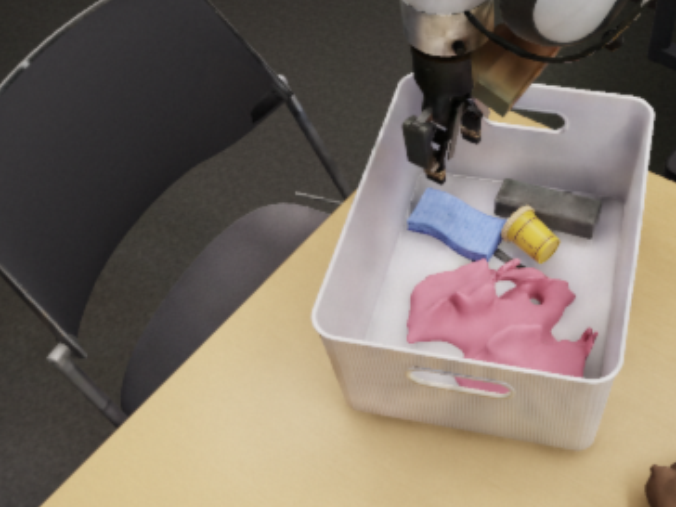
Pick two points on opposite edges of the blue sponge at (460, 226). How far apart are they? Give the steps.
Real size ~ 11.3 cm
Edge pixels: (416, 207), (499, 244)
Size in the image = sqrt((499 - 416)**2 + (244 - 207)**2) = 91 px
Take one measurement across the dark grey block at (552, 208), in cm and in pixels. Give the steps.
Real size ~ 12.8 cm
Edge pixels: (496, 195), (598, 220)
Size in the image = sqrt((598 - 496)**2 + (220 - 195)**2) = 105 px
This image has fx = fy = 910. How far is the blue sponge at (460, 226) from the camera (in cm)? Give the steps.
Depth = focal length * real size / size in the image = 910 * 11.3 / 91 = 113.0 cm
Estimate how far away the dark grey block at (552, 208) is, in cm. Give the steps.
Depth = focal length * real size / size in the image = 910 * 12.8 / 105 = 110.9 cm
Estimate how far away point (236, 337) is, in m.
1.034
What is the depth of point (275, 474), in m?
0.931
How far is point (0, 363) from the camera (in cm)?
221.3
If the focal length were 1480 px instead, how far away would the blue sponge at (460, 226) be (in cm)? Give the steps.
Depth = focal length * real size / size in the image = 1480 * 11.3 / 91 = 183.8 cm
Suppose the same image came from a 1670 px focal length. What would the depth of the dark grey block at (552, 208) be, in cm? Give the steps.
Depth = focal length * real size / size in the image = 1670 * 12.8 / 105 = 203.6 cm
